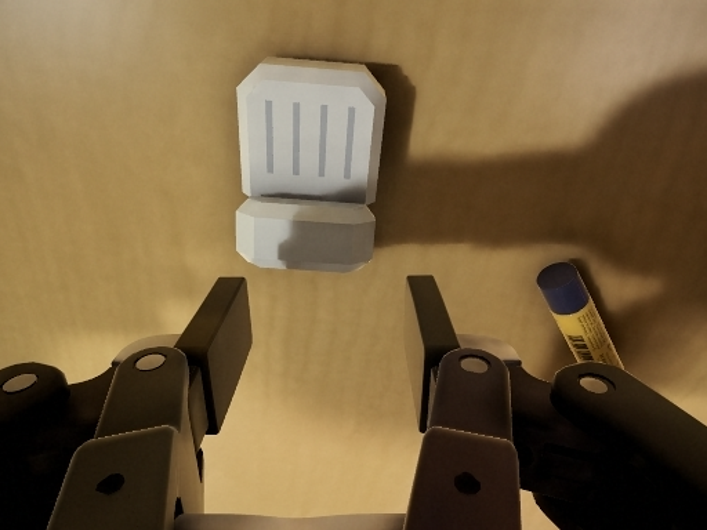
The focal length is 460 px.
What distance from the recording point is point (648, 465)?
0.063m

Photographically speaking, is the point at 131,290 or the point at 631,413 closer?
the point at 631,413

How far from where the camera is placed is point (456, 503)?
5.0cm

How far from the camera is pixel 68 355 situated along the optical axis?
0.215 metres

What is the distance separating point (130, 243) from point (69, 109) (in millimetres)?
52

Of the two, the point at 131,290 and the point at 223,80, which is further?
the point at 131,290

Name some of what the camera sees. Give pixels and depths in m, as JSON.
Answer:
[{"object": "yellow lip balm", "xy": [591, 334], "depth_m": 0.185}, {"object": "white earbud case", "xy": [318, 209], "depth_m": 0.140}]

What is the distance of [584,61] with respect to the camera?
0.146m

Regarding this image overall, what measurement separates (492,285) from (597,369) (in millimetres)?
116

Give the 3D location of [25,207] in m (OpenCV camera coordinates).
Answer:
(-0.124, -0.022, 0.175)

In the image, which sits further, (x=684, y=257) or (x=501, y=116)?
(x=684, y=257)

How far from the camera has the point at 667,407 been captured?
69 millimetres

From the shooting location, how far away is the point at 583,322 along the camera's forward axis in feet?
0.597

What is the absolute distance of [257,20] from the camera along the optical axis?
0.141m

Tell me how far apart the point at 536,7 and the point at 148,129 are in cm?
13.1

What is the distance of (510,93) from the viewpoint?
0.151 metres

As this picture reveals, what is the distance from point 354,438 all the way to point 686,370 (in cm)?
16.6

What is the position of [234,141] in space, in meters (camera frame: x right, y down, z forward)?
(-0.042, -0.043, 0.161)
